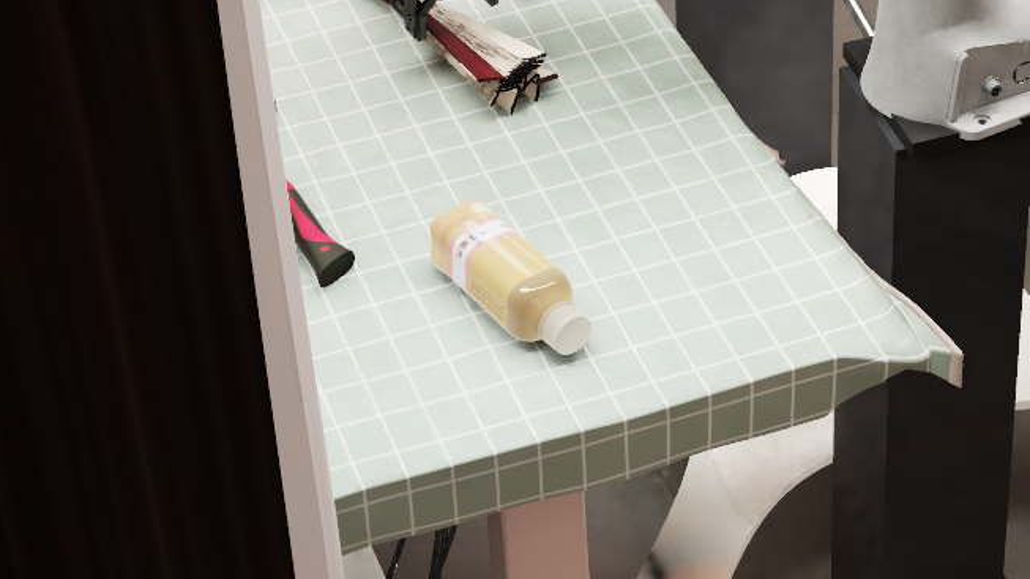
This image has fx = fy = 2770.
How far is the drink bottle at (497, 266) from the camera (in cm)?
241.5
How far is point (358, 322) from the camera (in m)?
2.436
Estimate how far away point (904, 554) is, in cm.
290.7
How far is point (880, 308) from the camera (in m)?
2.393
